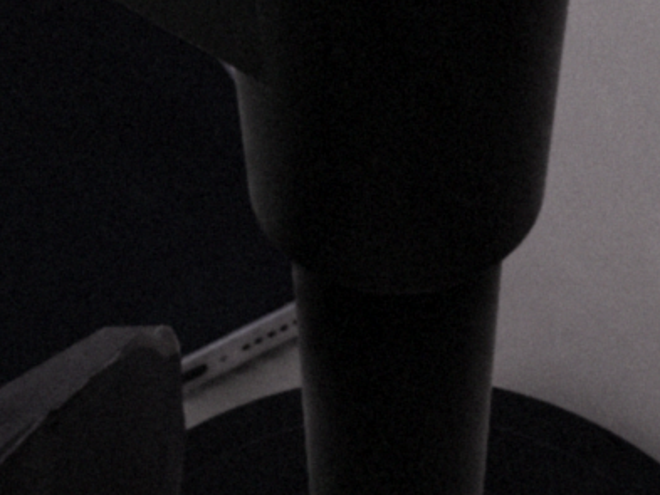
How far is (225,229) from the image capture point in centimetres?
24.8

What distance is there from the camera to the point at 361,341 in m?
0.11

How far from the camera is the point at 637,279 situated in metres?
0.25

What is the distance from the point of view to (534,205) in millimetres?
103

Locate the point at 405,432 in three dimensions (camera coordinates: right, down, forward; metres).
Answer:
(0.006, 0.015, 0.120)

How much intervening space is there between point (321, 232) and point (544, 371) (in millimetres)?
147

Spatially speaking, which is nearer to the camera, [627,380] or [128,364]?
[128,364]

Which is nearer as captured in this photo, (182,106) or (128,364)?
(128,364)

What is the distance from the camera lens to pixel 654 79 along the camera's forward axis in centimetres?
28.2

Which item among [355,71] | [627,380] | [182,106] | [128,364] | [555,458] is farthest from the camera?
[182,106]

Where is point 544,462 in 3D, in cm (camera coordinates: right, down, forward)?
(2.9, 2.9, 20.7)

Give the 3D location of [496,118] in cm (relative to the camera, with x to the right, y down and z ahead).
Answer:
(1.0, -0.8, 9.1)

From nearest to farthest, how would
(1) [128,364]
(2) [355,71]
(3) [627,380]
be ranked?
(2) [355,71], (1) [128,364], (3) [627,380]

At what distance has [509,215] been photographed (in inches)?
3.94

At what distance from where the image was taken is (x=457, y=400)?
0.391 feet

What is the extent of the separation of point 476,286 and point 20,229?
6.10 inches

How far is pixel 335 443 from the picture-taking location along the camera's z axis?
0.12 meters

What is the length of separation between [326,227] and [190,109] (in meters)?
0.17

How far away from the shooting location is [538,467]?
0.21 metres

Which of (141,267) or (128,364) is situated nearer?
(128,364)

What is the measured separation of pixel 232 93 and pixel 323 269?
16.8 centimetres

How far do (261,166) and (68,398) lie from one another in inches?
0.76
